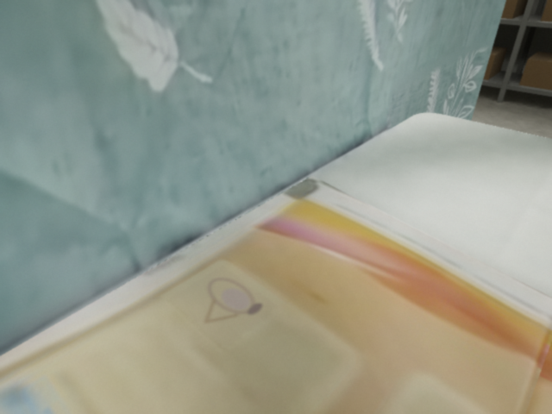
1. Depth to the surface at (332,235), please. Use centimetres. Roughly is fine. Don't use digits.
Twenty-five centimetres
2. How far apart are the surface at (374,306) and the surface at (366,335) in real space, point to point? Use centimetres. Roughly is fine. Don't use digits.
Two centimetres
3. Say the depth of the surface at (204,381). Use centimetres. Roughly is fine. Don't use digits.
Seventeen centimetres
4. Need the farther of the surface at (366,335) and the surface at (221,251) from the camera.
The surface at (221,251)
